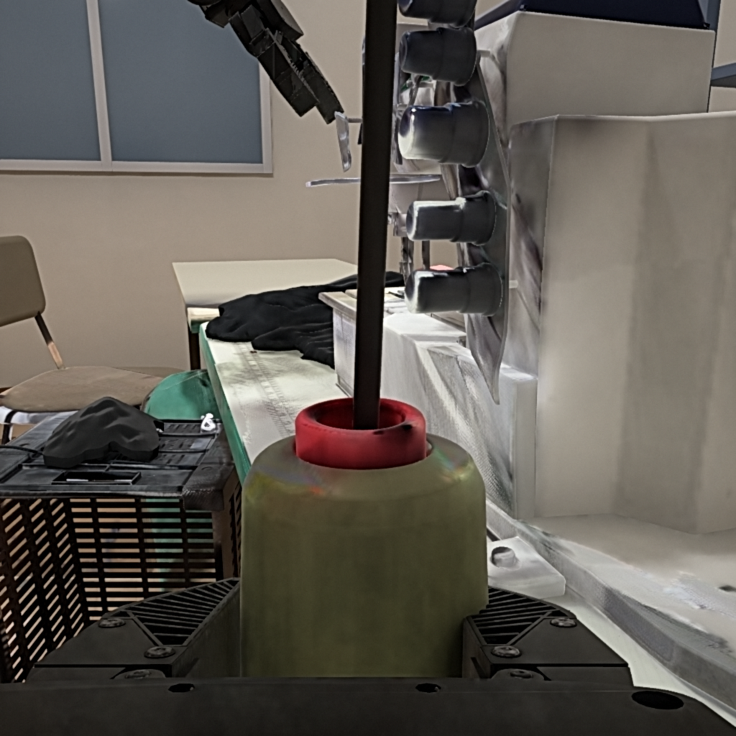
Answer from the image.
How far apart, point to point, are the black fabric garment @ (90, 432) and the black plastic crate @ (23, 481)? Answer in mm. 107
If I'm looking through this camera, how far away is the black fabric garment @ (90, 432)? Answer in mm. 935
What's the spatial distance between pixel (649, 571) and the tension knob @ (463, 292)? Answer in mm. 161
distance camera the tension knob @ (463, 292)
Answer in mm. 315
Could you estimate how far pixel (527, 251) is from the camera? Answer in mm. 353
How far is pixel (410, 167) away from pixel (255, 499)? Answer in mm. 414
